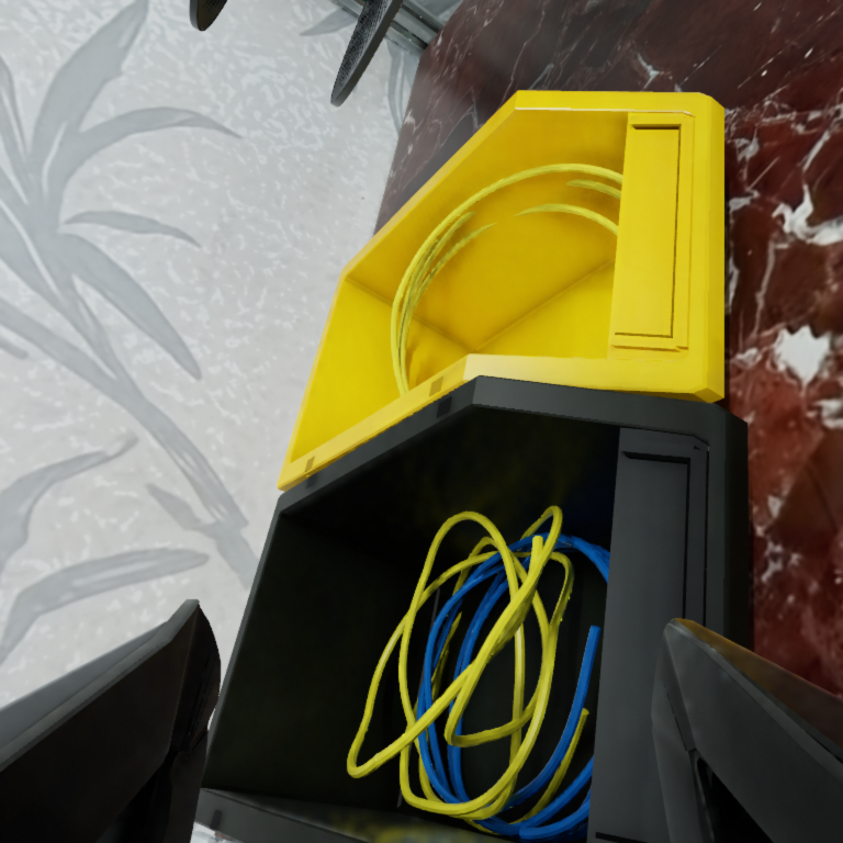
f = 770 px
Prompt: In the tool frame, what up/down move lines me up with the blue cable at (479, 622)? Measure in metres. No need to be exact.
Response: The up/down offset of the blue cable at (479, 622) from the tool axis, in the end effector's frame, is 0.12 metres down.

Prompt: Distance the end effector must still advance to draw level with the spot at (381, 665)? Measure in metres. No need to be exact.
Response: Approximately 0.17 metres.

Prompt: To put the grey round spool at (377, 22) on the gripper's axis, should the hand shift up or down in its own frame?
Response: Move up.

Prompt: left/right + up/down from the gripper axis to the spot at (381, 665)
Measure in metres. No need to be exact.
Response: The sideways and vertical offset from the gripper's axis to the spot at (381, 665) is 0.02 metres to the left and 0.13 metres down.

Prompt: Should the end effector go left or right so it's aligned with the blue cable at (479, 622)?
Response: Right!

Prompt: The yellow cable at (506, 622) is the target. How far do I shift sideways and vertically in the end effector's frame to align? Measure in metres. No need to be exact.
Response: You'd move 0.02 metres to the right and 0.06 metres down.

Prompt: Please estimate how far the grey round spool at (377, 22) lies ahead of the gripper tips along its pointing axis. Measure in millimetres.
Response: That'd be 252 millimetres.

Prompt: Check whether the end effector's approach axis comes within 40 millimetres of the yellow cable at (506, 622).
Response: No.

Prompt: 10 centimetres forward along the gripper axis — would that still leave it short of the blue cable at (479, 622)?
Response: Yes.

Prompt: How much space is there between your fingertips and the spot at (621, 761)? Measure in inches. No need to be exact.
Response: Distance is 4 inches.

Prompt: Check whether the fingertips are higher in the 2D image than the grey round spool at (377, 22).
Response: No.

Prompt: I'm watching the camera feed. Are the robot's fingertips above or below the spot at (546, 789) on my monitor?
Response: In the shot, the robot's fingertips are above the spot at (546, 789).

